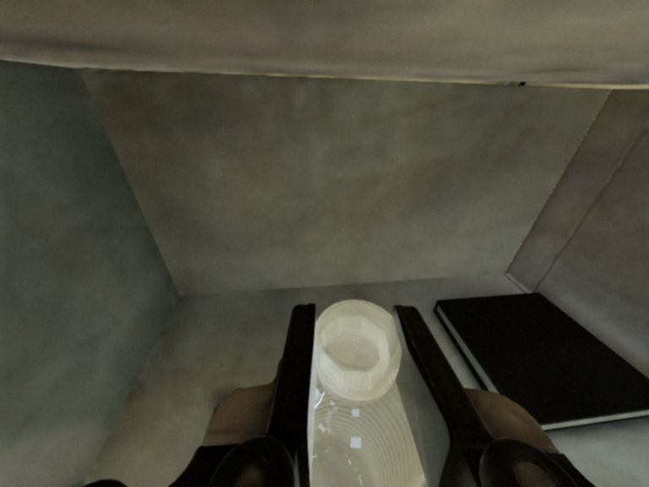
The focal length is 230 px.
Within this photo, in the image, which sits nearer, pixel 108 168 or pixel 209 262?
pixel 108 168

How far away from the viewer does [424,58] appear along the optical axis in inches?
4.65

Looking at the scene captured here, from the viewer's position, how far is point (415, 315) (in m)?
0.067

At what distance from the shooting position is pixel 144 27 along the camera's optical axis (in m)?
0.071

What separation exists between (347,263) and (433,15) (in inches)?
12.51

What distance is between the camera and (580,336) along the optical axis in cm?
27.8

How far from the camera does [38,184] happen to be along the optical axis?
16.4 centimetres

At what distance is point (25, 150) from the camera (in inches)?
6.18

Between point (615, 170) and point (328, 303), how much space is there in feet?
1.275

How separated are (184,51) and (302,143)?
15.0 centimetres

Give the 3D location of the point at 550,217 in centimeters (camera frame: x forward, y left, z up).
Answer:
(34.5, -33.6, 3.8)

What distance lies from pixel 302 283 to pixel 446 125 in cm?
28.6

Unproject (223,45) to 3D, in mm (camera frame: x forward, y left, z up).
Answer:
(96, 42, 82)

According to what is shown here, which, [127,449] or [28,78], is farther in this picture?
[127,449]

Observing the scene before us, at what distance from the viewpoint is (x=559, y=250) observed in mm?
338

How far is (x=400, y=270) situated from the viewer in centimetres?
38.4

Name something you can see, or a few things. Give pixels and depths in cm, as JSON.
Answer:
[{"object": "black notebook", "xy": [592, 376], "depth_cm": 23.7}]

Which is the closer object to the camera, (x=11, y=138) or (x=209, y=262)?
(x=11, y=138)
